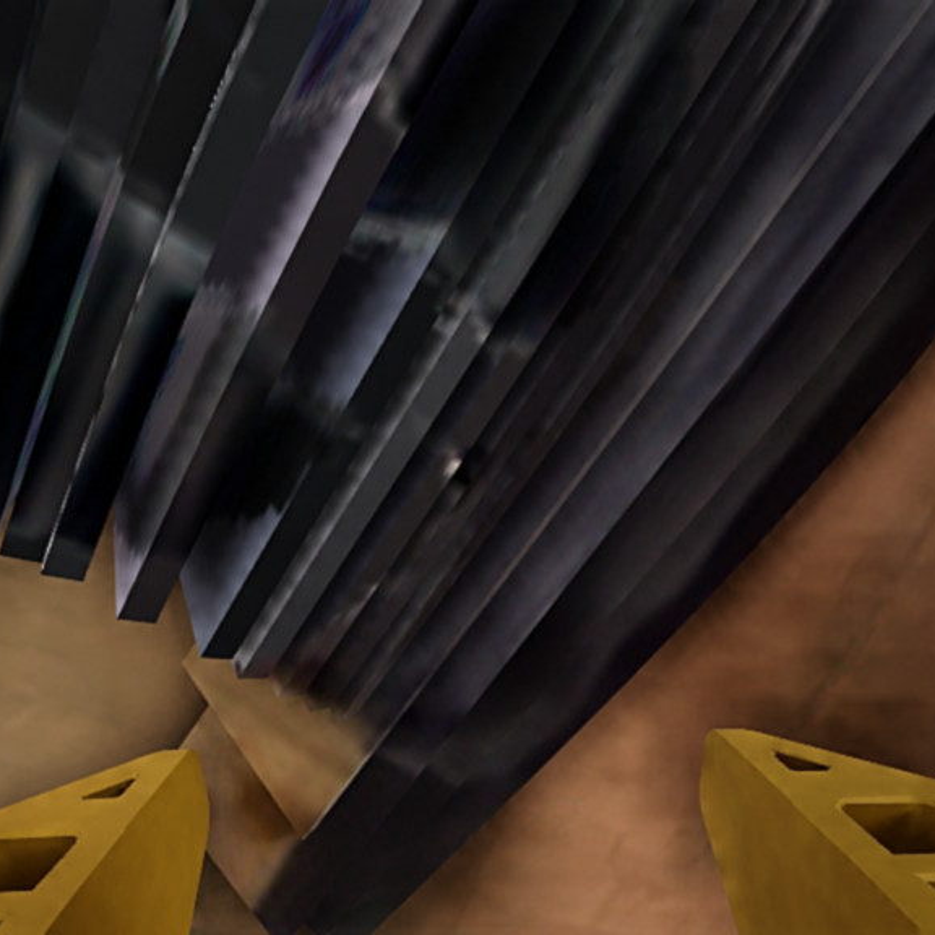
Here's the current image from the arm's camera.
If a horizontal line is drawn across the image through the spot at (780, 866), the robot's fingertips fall above it.
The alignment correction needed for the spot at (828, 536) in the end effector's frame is 6.2 cm to the right and 2.2 cm up.
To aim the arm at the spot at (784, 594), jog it 5.5 cm to the right and 1.2 cm up.
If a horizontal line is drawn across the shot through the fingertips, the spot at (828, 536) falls above it.
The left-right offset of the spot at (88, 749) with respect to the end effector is 5.5 cm to the left.
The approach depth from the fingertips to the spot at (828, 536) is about 2.5 cm.
